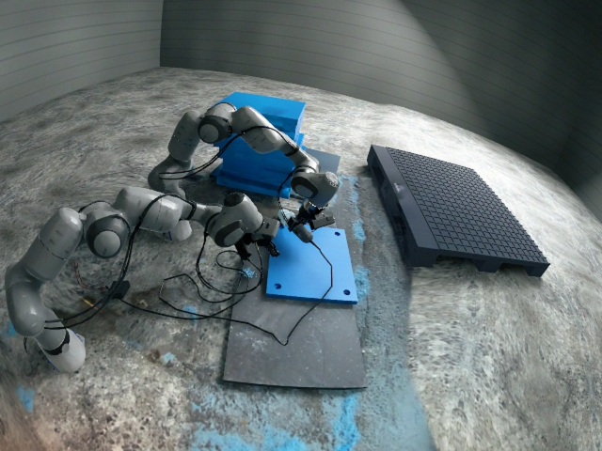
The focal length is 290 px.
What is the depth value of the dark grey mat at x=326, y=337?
100.7 cm
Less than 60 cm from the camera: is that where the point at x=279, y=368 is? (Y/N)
N
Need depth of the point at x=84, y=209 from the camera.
64.1 cm
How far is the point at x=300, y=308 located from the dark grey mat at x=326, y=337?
15.6 cm
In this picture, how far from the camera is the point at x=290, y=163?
150.4 cm
